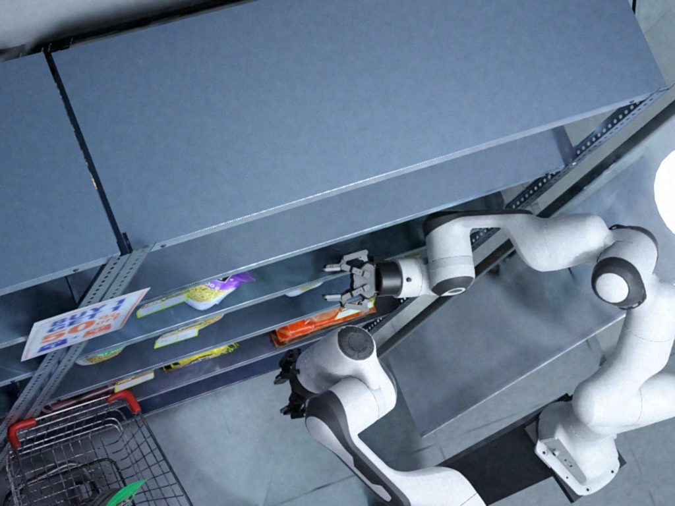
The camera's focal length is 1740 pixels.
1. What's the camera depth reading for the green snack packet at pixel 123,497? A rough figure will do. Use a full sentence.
From the lens, the green snack packet at pixel 123,497 is about 14 ft away.
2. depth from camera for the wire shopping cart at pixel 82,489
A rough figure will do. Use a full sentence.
The wire shopping cart at pixel 82,489 is at a depth of 15 ft.
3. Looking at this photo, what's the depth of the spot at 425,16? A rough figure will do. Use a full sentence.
The spot at 425,16 appears at a camera distance of 11 ft.
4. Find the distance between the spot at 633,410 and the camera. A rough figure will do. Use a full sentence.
As far as I can tell, the spot at 633,410 is 12 ft from the camera.
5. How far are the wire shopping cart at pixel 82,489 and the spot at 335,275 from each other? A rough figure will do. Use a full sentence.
Taking depth into account, the wire shopping cart at pixel 82,489 and the spot at 335,275 are 4 ft apart.
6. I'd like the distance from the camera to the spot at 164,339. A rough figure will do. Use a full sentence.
The camera sees the spot at 164,339 at a depth of 12 ft.
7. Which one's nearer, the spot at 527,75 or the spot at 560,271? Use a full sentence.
Comparing how far the spot at 527,75 and the spot at 560,271 are from the camera, the nearer is the spot at 527,75.
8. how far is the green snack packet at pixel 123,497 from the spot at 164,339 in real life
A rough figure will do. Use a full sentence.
The vector from the spot at 164,339 to the green snack packet at pixel 123,497 has a length of 2 ft.
